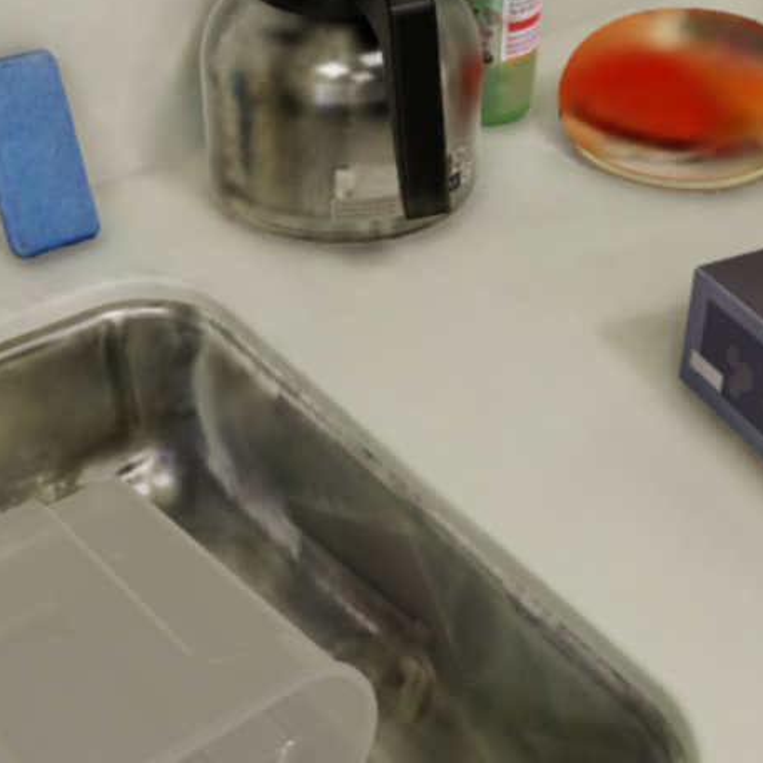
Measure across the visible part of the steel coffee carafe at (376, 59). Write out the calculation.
True size ≈ 15.7 cm
Opposite edges: (200, 59), (482, 59)
Size in pixels = 482 − 200 = 282 px
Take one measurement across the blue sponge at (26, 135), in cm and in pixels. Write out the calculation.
True size ≈ 10.8 cm
Opposite edges: (5, 57), (58, 248)
Size in pixels = √((58 − 5)² + (248 − 57)²) = 198 px
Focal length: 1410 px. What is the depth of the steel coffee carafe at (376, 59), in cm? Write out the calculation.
Distance from the camera = focal length × true size / size in pixels = 1410 × 15.7 / 282 = 78.5 cm
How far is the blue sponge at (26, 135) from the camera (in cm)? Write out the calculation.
Distance from the camera = focal length × true size / size in pixels = 1410 × 10.8 / 198 = 76.9 cm
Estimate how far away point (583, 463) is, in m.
0.65
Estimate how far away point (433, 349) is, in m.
0.72
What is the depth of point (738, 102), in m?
0.88
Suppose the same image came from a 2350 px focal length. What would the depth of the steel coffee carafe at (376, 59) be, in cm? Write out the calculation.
Distance from the camera = focal length × true size / size in pixels = 2350 × 15.7 / 282 = 130.8 cm
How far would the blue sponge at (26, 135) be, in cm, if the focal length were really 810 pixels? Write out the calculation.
Distance from the camera = focal length × true size / size in pixels = 810 × 10.8 / 198 = 44.2 cm
